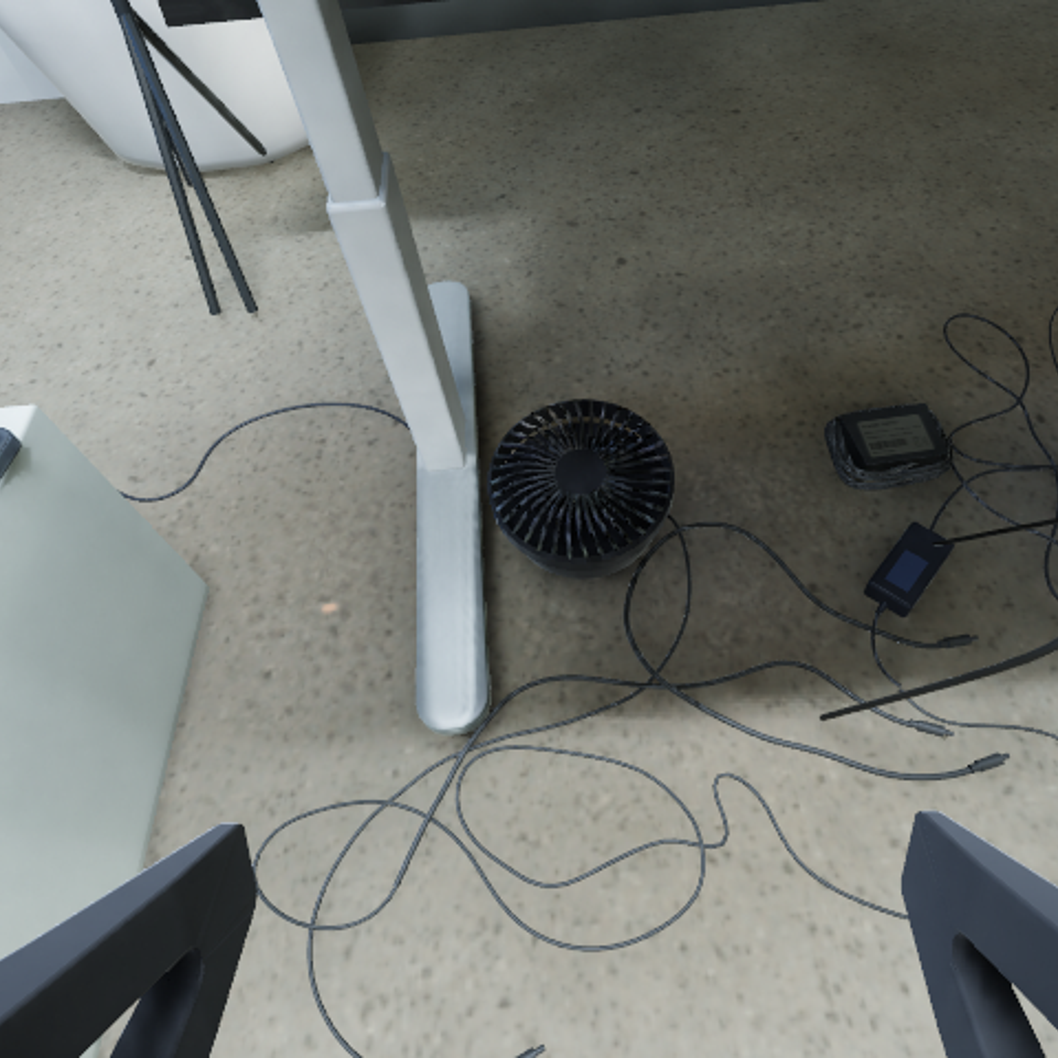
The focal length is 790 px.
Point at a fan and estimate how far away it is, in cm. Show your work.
Position in the image: (607, 501)
Opposite edges: (518, 549), (646, 421)
Size in the image = √((646 - 518)² + (549 - 421)²) = 181 px
Physical size ≈ 20.9 cm
Depth = focal length × physical size / size in the image = 790 × 20.9 / 181 = 91.2 cm
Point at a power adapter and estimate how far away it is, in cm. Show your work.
Position in the image: (911, 439)
Opposite edges: (846, 445), (938, 432)
Size in the image = √((938 - 846)² + (445 - 432)²) = 93 px
Physical size ≈ 11.0 cm
Depth = focal length × physical size / size in the image = 790 × 11.0 / 93 = 93.4 cm
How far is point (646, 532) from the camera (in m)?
0.836
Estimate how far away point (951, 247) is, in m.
1.174
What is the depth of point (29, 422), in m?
0.639
